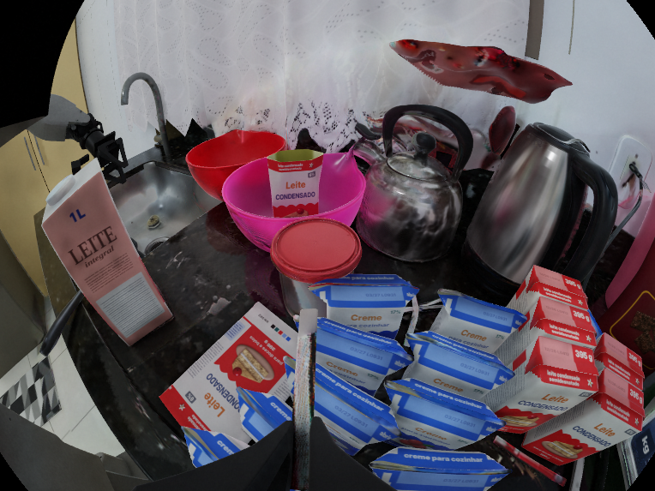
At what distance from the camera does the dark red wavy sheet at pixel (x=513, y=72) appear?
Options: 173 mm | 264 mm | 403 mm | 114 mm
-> 173 mm
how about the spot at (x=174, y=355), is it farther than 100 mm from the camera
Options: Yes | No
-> Yes
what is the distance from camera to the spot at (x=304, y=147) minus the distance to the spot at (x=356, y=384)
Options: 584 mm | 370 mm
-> 370 mm
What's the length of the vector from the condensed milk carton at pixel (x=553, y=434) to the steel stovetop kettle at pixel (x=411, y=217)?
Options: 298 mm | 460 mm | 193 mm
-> 298 mm
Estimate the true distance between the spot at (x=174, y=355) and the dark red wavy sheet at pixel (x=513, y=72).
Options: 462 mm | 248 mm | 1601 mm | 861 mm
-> 462 mm
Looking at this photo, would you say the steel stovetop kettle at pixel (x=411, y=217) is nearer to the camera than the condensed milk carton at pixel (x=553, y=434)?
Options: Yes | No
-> No
